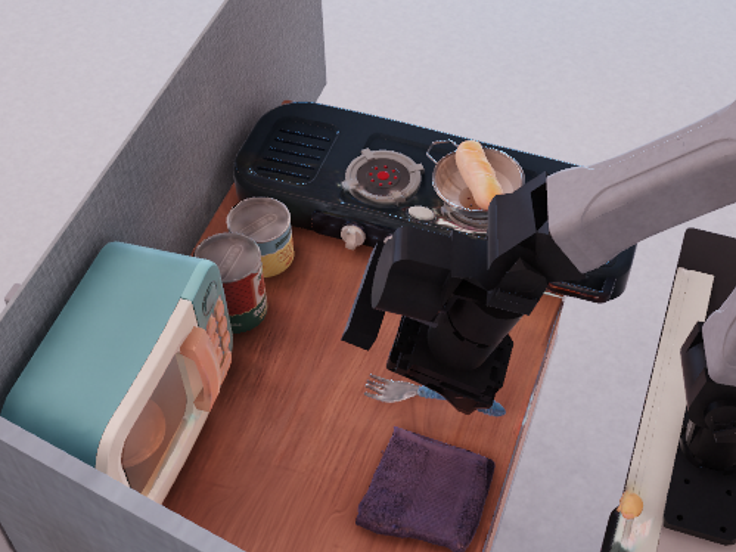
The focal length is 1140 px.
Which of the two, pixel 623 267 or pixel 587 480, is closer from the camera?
pixel 623 267

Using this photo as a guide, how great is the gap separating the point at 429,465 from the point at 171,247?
37.3cm

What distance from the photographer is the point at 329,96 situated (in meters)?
2.524

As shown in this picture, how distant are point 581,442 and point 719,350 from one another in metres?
1.027

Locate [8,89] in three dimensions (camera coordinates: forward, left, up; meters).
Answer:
(2.547, 0.761, 0.394)

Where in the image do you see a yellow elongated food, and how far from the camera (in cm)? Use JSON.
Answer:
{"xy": [472, 174], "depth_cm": 119.3}

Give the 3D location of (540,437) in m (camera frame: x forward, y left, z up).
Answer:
(1.936, -0.296, -0.277)

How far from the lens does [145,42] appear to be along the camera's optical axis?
2.650 metres

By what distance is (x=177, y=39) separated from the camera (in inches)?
104.59

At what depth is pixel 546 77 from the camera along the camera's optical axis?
2561 millimetres

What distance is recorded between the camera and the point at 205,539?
0.813 m

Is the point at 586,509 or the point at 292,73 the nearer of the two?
the point at 292,73

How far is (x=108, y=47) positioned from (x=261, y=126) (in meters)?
1.431

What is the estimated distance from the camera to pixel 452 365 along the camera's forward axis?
38.31 inches

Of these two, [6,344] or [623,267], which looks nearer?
[6,344]

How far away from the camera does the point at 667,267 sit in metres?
2.185

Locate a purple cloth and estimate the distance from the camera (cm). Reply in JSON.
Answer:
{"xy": [424, 495], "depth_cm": 103.6}

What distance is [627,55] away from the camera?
8.564 ft

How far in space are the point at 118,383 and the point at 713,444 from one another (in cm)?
52.7
